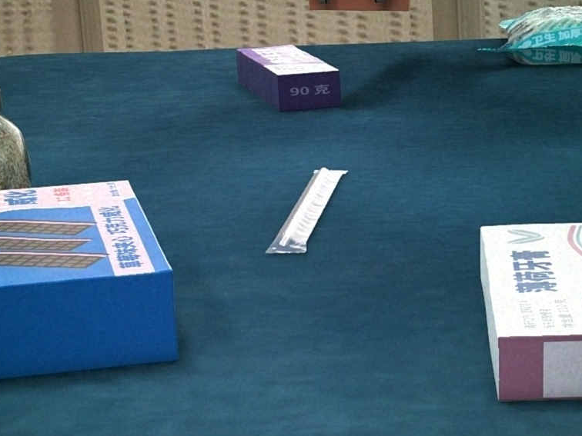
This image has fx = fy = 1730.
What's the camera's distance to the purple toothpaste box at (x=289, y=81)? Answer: 57.9 in
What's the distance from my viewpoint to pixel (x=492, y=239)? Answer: 35.0 in
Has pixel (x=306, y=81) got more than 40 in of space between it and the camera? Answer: yes
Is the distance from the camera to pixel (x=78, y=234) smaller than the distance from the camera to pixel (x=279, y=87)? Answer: yes
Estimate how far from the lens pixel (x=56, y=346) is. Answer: 31.4 in
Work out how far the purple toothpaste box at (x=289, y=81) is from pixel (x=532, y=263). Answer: 25.9 in
